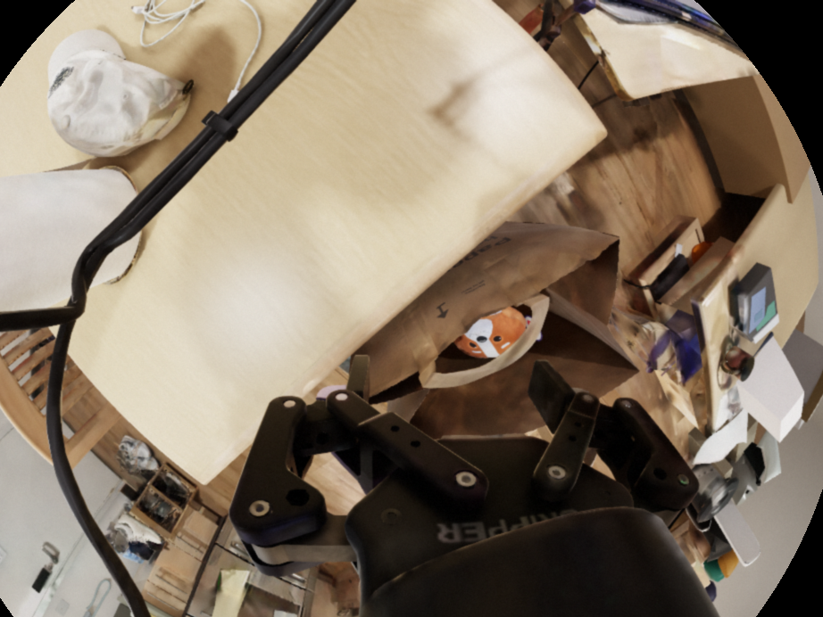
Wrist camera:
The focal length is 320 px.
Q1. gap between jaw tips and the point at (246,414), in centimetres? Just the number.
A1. 30.3

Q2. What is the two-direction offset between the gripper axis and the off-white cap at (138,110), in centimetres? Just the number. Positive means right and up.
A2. (-27.0, 21.1)

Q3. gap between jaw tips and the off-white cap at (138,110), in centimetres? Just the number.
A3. 35.3

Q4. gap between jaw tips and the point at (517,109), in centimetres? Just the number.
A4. 25.3

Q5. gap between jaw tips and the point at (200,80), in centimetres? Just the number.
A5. 36.5

